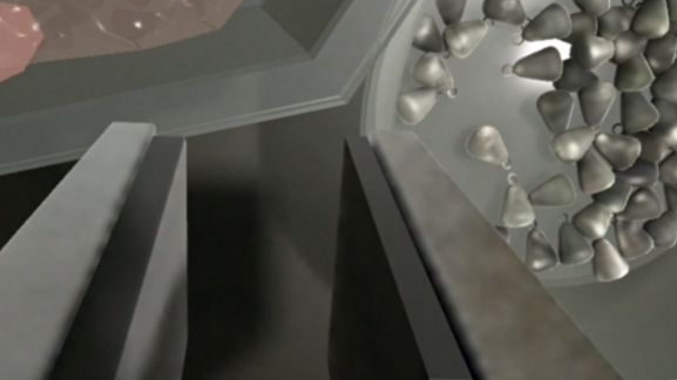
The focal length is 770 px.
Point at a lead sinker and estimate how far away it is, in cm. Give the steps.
Pixel: (472, 32)
Edge pixels: (447, 52), (475, 20)
Span in the image = √((475 - 447)² + (52 - 20)²) = 43 px
True span ≈ 1.0 cm
Depth = focal length × true span / span in the image = 770 × 1.0 / 43 = 17.9 cm
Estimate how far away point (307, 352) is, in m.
0.222
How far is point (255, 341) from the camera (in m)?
0.222
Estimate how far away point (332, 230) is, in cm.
21.3
